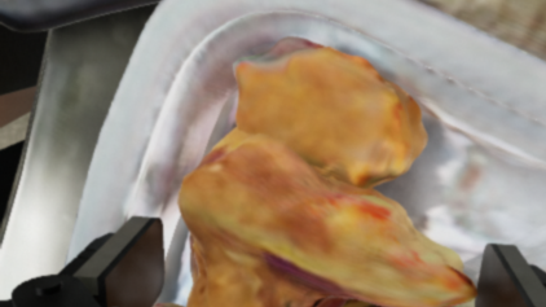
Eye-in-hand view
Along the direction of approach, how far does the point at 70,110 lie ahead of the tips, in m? About 0.040 m.
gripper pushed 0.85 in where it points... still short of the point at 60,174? Yep
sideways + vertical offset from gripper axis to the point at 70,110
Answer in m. You'd move 0.085 m left and 0.032 m up.
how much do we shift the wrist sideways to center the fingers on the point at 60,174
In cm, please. Just about 9.2 cm left.
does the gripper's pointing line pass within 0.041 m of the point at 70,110 Nope
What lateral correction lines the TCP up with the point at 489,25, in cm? Roughly 4.2 cm right.
